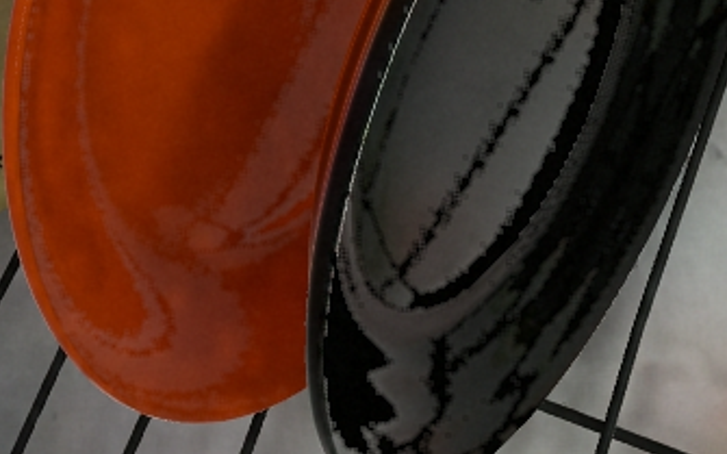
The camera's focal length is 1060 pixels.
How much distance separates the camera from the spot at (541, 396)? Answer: 0.236 metres
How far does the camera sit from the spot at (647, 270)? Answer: 0.263 metres
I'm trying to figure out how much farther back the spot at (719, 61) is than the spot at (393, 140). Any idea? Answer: 0.078 metres
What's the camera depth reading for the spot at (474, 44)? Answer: 0.175 metres
